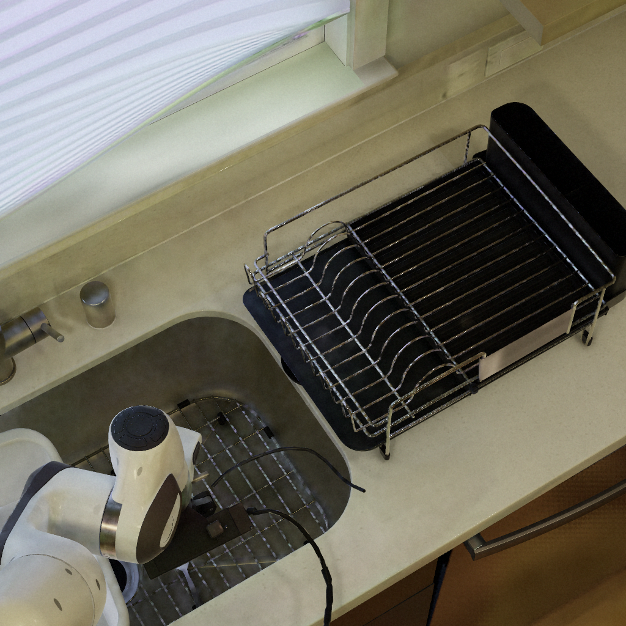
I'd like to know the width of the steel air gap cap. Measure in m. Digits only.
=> 0.04
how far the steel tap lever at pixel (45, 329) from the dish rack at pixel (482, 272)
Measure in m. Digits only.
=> 0.62
